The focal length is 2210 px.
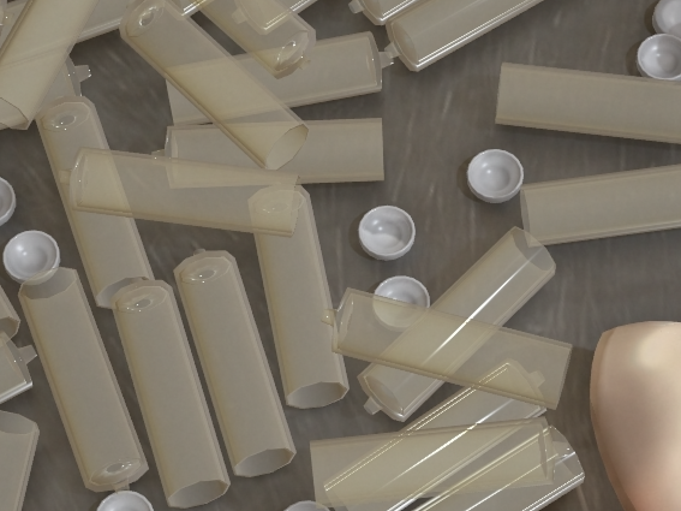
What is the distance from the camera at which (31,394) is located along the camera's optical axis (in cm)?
49.1

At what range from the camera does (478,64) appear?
0.526 m

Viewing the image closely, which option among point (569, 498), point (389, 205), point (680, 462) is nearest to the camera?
point (680, 462)

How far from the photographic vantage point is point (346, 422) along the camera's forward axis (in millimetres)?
486

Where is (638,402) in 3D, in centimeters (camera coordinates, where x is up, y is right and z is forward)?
(-2.9, 6.0, 44.5)

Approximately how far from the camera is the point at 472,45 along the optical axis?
0.528 meters

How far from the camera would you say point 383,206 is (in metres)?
0.505

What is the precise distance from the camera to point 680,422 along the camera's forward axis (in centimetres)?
43.9

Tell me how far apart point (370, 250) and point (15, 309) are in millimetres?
82

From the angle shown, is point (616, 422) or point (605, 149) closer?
point (616, 422)

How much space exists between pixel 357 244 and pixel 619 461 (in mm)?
92

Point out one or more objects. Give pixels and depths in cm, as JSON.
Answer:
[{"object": "translucent vial", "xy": [426, 331], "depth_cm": 46.3}, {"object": "translucent tube", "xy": [180, 451], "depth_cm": 46.8}]

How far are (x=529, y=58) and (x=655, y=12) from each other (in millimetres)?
32

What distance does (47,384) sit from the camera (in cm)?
49.2

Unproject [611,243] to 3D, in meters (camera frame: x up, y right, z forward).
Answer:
(0.003, 0.062, 0.504)

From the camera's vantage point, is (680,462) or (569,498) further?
(569,498)

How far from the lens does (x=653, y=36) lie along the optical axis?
523 millimetres

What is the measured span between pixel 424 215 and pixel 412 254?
0.010 metres
